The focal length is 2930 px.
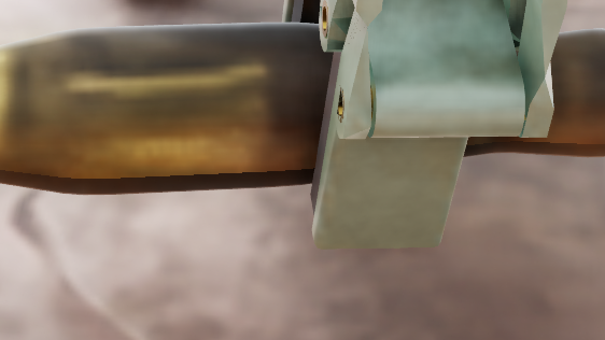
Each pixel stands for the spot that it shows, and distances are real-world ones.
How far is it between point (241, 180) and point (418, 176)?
35mm

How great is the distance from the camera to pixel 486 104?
455 millimetres

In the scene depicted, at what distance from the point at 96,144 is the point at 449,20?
7.4 centimetres

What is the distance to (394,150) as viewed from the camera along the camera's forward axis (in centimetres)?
49.3

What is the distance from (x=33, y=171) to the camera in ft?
1.671

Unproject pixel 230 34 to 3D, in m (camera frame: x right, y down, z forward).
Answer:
(-0.013, -0.024, 0.514)

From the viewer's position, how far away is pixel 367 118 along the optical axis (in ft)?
1.486

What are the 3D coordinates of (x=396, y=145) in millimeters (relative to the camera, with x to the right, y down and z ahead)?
(16, -4, 492)

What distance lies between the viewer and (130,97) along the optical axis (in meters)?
0.505

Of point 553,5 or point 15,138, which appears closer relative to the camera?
point 553,5

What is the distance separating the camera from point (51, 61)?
1.664ft

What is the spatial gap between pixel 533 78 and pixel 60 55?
0.093 meters

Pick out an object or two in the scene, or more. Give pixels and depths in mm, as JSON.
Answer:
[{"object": "long screwdriver", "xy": [211, 98], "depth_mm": 507}]

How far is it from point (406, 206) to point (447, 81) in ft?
0.179

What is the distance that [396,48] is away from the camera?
1.506ft

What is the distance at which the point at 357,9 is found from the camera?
44.3 cm

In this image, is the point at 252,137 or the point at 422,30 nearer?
the point at 422,30
